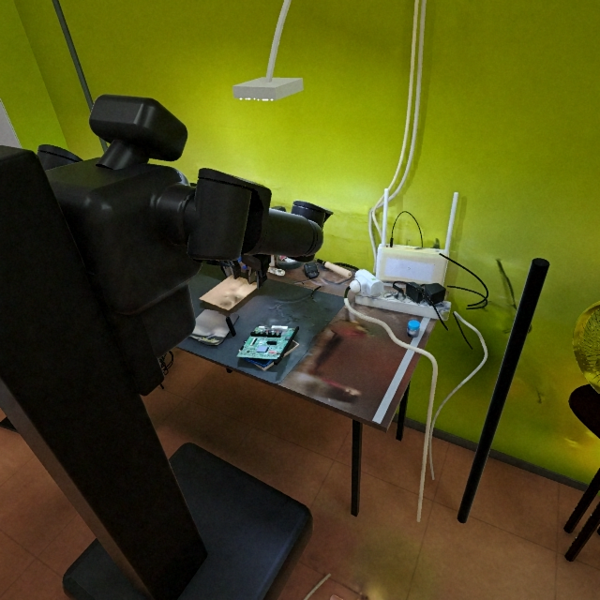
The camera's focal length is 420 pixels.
Need depth of the white power strip at <386, 304> from the camera. -> About 1.28 m.
Need depth of the green circuit board at <269, 347> from the camera. -> About 1.14 m.
Need depth of the tan card at <236, 290> from the camera. -> About 1.36 m.
Need depth of point <151, 286> from the camera. -> About 0.71 m.
Need depth of point <218, 353> from the camera. -> About 1.18 m.
Need depth of point <269, 308> from the camera. -> About 1.33 m.
How far does point <425, 252> lie from the point of view of this shot? -> About 1.28 m.
Give me the depth of point <203, 280>. -> About 1.49 m.
